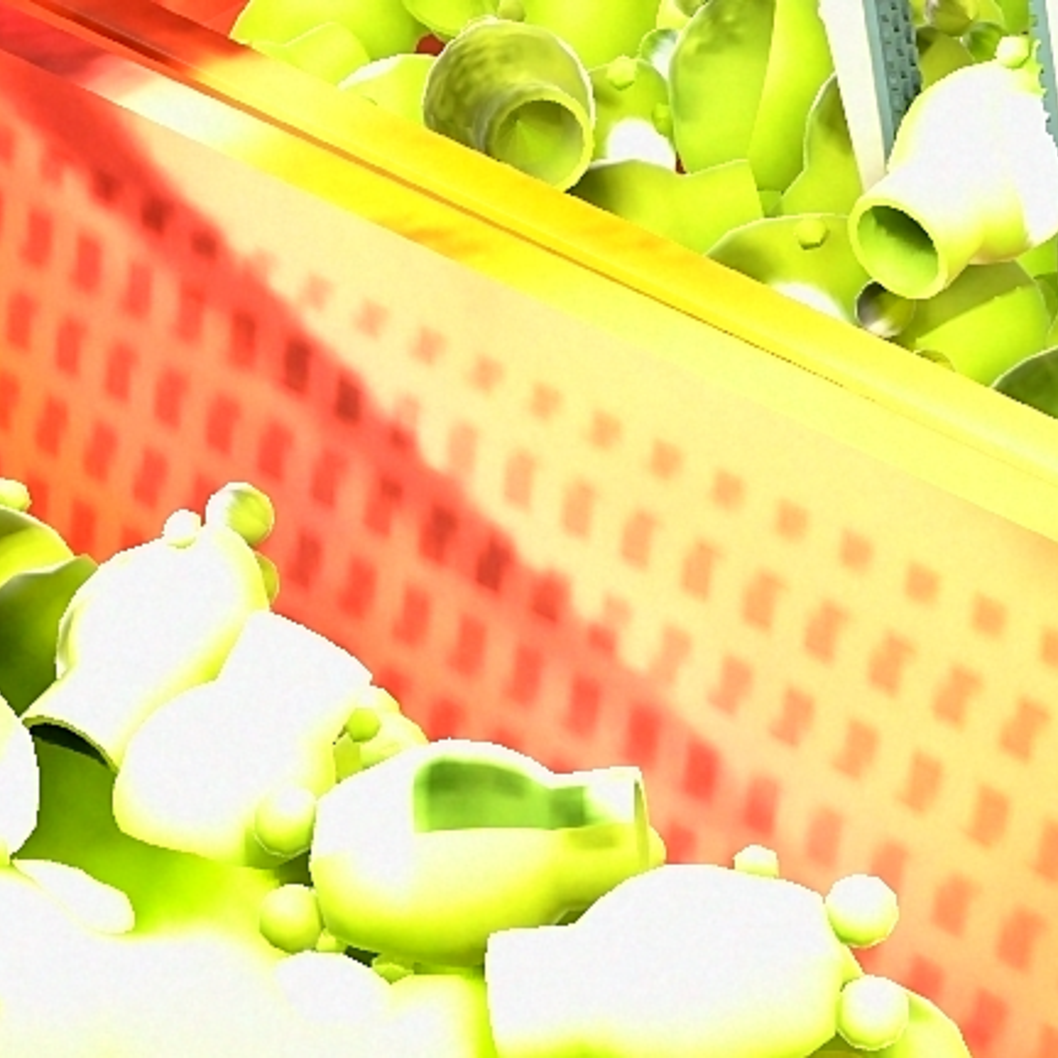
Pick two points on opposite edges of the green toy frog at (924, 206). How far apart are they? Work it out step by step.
Actual span ≈ 3.8 cm
Edge pixels: (855, 253), (1045, 125)
Span in pixels = √((1045 − 855)² + (253 − 125)²) = 229 px
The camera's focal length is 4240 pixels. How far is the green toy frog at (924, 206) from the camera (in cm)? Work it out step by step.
Distance from the camera = focal length × actual span / span in pixels = 4240 × 3.8 / 229 = 70.4 cm
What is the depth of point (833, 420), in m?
0.61
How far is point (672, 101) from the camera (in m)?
0.81
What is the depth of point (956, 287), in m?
0.75
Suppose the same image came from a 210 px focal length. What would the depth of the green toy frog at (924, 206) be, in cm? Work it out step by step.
Distance from the camera = focal length × actual span / span in pixels = 210 × 3.8 / 229 = 3.5 cm
